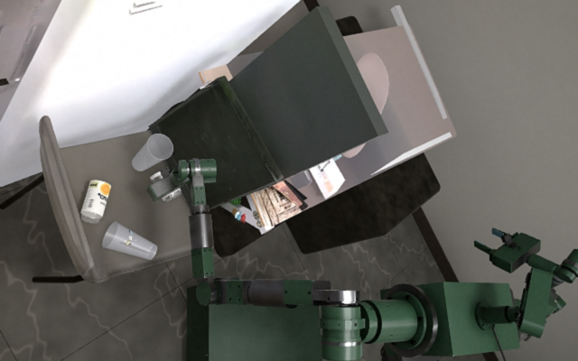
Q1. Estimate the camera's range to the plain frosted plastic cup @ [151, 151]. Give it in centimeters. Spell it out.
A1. one hundred fifty-eight centimetres

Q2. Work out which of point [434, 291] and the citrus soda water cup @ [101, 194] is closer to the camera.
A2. point [434, 291]

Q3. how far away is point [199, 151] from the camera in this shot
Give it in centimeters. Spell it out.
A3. one hundred fifty-seven centimetres

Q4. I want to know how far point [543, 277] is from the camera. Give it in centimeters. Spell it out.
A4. one hundred seven centimetres

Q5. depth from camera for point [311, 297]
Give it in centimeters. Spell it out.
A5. one hundred seven centimetres

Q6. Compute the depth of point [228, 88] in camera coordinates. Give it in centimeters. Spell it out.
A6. one hundred thirty-eight centimetres

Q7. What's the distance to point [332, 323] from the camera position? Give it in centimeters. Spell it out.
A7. one hundred one centimetres

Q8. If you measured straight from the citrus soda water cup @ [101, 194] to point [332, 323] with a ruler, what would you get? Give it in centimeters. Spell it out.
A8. eighty-one centimetres

